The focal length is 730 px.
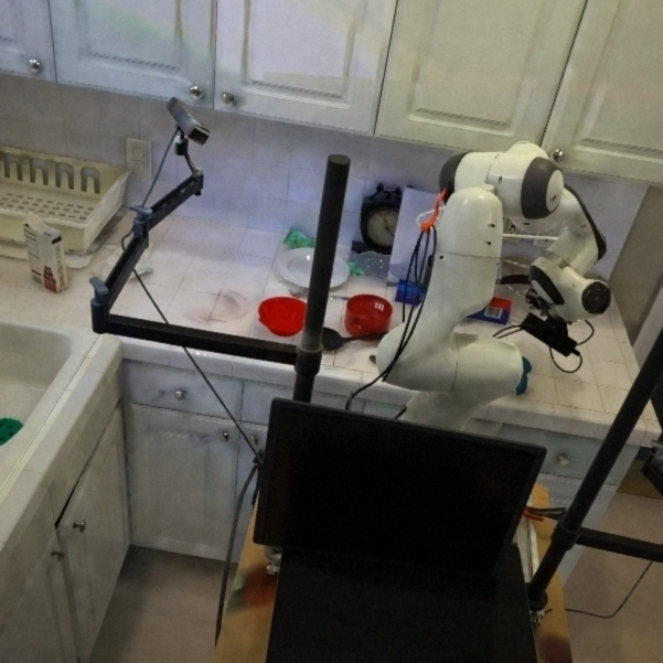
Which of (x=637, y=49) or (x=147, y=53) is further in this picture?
(x=147, y=53)

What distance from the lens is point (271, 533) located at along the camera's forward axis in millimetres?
1070

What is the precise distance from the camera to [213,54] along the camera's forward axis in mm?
1651

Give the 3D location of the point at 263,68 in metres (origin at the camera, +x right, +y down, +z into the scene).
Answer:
(-0.154, -0.593, 1.652)

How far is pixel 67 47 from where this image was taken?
1675 mm

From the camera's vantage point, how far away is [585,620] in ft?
7.738

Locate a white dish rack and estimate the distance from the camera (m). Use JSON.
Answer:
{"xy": [6, 224], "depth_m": 1.957}

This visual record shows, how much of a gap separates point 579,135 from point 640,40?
0.734 ft

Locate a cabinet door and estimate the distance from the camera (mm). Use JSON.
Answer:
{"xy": [169, 464], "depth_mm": 2014}

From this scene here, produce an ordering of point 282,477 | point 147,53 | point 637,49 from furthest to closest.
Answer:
point 147,53 > point 637,49 > point 282,477

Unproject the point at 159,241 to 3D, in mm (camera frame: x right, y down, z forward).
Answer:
(-504, -265, 2136)

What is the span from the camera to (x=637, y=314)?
90.05 inches

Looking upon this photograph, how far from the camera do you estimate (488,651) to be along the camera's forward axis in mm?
1003

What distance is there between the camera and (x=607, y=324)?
6.836 ft

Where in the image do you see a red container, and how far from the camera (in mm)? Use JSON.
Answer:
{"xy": [363, 314], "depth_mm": 1958}

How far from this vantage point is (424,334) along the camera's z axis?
122.0 centimetres

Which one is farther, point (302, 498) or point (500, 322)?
point (500, 322)

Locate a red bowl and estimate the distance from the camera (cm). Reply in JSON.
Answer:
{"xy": [287, 310], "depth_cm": 190.6}

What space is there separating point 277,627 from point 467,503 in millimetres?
310

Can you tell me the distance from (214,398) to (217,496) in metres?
0.376

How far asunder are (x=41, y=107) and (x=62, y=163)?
172mm
